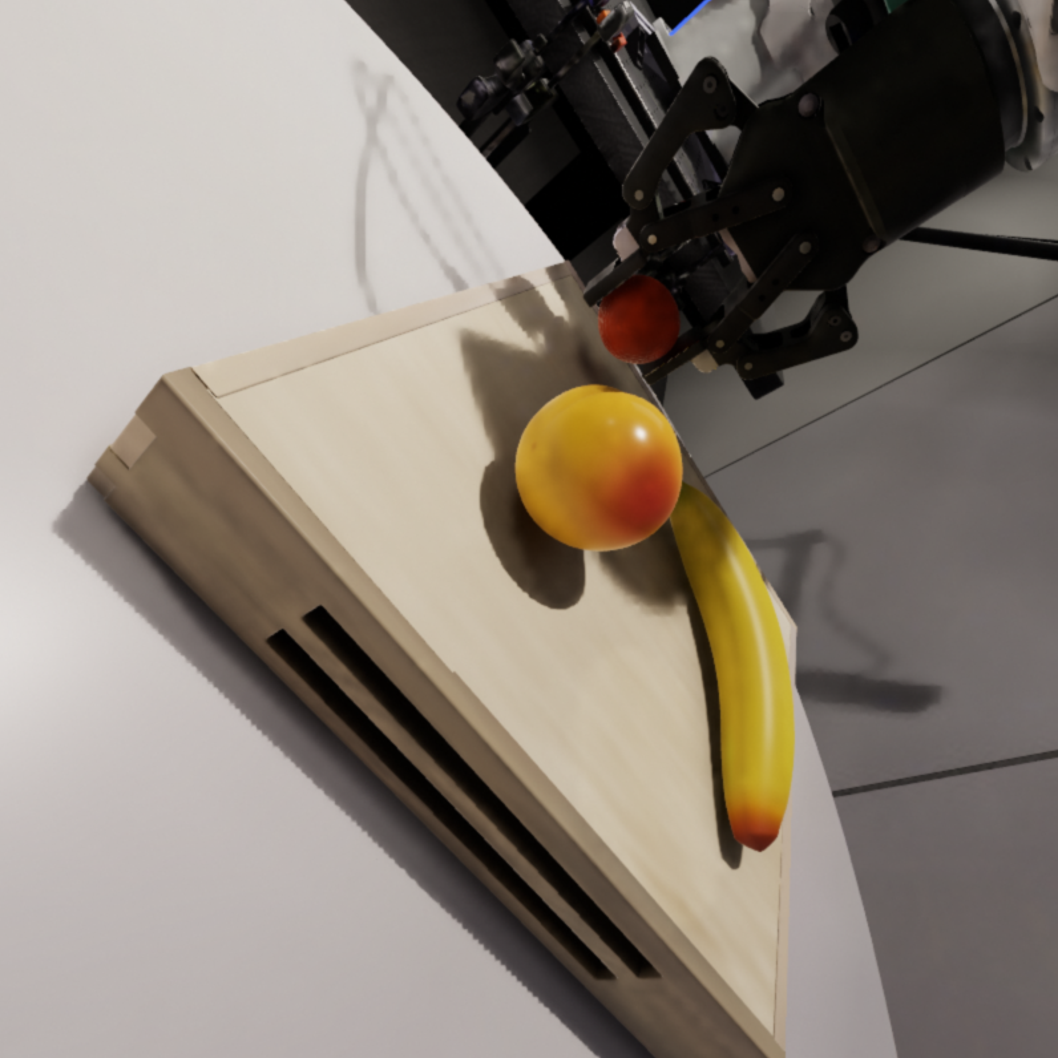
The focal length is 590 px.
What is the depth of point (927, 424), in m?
1.538
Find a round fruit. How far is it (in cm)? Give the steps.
Pixel: (581, 472)
Edge pixels: (598, 385), (598, 551)
Apparent size = 551 - 385 = 166 px
Actual size: about 5.7 cm
Depth = focal length * actual size / apparent size = 590 * 5.7 / 166 = 20.3 cm
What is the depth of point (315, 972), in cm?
16.1
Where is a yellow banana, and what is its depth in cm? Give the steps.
Pixel: (747, 744)
Edge pixels: (711, 499), (777, 837)
Apparent size = sqrt((777 - 711)^2 + (837 - 499)^2) = 344 px
Actual size: about 16.0 cm
Depth = focal length * actual size / apparent size = 590 * 16.0 / 344 = 27.4 cm
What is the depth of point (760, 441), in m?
2.005
